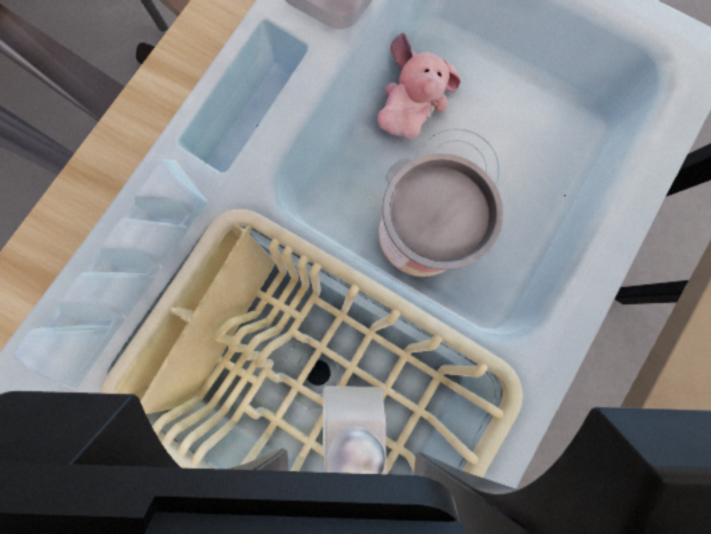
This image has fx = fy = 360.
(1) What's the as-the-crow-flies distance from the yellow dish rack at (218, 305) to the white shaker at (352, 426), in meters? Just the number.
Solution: 0.097
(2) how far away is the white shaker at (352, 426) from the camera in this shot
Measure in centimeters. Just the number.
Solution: 17.4
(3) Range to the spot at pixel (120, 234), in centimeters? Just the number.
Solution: 17.3
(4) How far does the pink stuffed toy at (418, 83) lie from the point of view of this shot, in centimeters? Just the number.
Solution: 23.3
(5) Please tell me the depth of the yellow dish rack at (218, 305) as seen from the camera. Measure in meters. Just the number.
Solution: 0.196
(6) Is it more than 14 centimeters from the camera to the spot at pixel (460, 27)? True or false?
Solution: True.
